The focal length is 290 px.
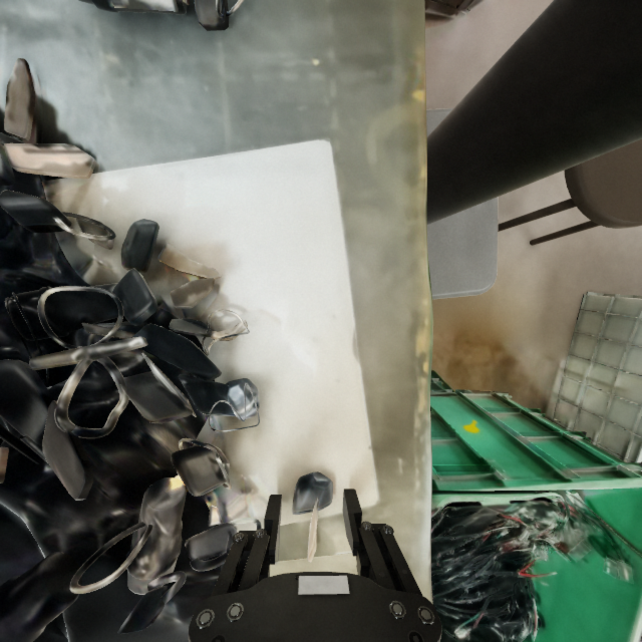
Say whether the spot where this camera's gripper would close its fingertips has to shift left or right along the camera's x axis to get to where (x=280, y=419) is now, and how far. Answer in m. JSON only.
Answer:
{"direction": "left", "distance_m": 0.020}

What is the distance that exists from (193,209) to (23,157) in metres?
0.072

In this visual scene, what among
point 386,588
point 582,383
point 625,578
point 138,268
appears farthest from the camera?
point 582,383

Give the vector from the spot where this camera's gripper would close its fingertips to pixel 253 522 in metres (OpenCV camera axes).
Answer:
(-0.038, 0.015, 0.006)

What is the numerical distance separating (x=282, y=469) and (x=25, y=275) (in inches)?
6.78

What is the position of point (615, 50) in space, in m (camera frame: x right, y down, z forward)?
(0.177, -0.162, 0.173)

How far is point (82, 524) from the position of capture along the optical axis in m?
0.120

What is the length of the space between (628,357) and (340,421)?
1.231m

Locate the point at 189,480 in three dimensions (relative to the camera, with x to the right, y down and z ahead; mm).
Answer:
(-64, 77, 139)

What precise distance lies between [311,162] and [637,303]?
1277 millimetres

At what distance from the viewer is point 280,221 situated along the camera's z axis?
0.157 m

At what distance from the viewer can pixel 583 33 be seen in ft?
0.605

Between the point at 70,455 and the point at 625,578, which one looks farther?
the point at 625,578

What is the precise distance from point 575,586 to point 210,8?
97.4 cm

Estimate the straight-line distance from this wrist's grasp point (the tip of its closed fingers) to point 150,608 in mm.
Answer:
87

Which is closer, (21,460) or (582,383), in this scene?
(21,460)

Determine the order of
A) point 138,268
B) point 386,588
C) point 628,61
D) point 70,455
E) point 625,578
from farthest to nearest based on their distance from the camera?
1. point 625,578
2. point 628,61
3. point 138,268
4. point 386,588
5. point 70,455

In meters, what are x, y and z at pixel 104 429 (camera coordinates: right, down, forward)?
(-0.077, 0.039, 0.102)

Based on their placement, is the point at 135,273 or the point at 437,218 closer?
the point at 135,273

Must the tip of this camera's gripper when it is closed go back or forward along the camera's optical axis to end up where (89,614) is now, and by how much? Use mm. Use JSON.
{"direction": "back", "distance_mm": 42}

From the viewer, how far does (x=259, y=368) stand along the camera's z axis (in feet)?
0.554

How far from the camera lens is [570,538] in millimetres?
585

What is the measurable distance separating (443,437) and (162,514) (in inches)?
20.77

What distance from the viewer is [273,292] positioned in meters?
0.163

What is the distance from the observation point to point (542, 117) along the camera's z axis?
9.11 inches

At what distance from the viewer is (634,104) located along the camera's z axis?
0.186 meters

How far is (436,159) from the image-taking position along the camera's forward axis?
38.0 cm
